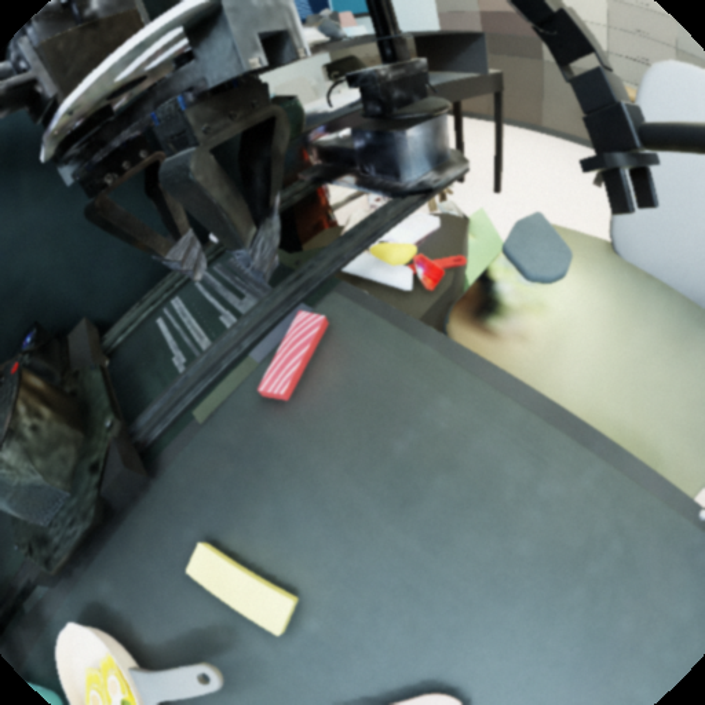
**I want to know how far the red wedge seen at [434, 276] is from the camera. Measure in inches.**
22.9 inches.

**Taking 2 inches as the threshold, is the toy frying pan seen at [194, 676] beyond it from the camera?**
Yep.

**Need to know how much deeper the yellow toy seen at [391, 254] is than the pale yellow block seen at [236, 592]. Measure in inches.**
17.4 inches.

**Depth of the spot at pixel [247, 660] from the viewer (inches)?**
4.9 inches.

